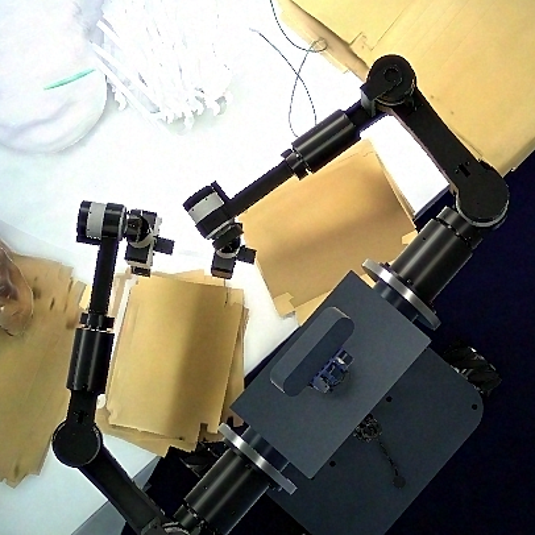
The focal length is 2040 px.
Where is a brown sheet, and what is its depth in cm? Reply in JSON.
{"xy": [183, 368], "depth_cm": 395.2}
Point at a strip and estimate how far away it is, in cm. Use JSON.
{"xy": [198, 65], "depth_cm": 396.5}
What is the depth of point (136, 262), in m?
3.603
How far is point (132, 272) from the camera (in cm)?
372.6
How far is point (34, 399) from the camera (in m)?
3.928
